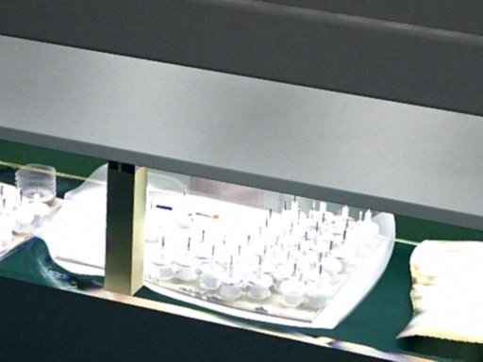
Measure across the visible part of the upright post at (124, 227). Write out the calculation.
Actual span ≈ 5.6 cm
Endpoints: (105, 227), (145, 228)
Span in the image = √((145 − 105)² + (228 − 227)²) = 40 px
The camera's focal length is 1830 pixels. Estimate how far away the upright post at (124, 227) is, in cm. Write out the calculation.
Distance from the camera = focal length × actual span ÷ span in the image = 1830 × 5.6 ÷ 40 = 256.2 cm
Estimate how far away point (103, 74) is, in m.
2.122
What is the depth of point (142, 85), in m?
2.092
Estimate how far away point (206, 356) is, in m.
1.070
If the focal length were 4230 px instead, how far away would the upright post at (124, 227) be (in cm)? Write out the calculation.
Distance from the camera = focal length × actual span ÷ span in the image = 4230 × 5.6 ÷ 40 = 592.2 cm
